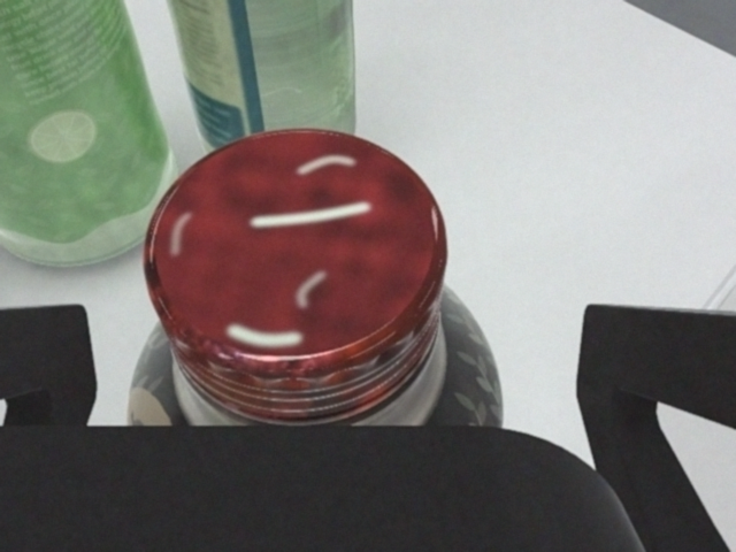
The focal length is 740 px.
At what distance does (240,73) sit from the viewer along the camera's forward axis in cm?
21.6

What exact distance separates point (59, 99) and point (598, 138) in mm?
188

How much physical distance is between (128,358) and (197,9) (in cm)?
10.4

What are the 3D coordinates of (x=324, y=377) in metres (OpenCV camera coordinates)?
(-0.005, 0.011, 0.082)

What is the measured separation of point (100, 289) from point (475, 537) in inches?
9.43

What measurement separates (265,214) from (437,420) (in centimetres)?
4.2

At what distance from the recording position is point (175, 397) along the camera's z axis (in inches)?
4.36

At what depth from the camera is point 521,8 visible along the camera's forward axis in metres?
0.321

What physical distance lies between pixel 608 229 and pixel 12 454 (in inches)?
9.92

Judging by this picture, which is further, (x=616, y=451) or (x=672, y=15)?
(x=672, y=15)

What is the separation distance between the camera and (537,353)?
0.753 feet

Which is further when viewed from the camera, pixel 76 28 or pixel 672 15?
pixel 672 15

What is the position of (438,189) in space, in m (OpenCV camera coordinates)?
(0.025, -0.031, 0.265)

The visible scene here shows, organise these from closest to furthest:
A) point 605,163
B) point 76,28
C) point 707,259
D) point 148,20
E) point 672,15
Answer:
1. point 76,28
2. point 707,259
3. point 605,163
4. point 148,20
5. point 672,15

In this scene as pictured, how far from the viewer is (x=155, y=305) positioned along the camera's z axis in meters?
0.085

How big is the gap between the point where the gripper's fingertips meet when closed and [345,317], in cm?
2.4

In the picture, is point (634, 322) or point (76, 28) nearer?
point (634, 322)

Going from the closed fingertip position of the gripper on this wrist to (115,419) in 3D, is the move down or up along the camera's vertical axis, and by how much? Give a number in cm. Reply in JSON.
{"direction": "down", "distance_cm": 3.2}

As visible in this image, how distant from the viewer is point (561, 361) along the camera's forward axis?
0.748 ft

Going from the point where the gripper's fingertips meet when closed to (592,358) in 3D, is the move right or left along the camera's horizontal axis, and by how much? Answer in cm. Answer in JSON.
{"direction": "right", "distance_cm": 3.4}

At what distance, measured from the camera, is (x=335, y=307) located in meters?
0.084

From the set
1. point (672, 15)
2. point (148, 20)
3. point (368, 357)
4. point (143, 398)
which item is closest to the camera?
point (368, 357)

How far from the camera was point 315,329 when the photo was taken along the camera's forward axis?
8.2 cm

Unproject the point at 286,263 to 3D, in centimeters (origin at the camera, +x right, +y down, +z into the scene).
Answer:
(-0.9, -0.1, 8.7)

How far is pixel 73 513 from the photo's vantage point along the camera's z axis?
0.85 inches

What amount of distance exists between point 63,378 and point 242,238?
0.031 m

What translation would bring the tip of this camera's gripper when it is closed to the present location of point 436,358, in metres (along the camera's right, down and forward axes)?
(0.015, 0.002, 0.005)
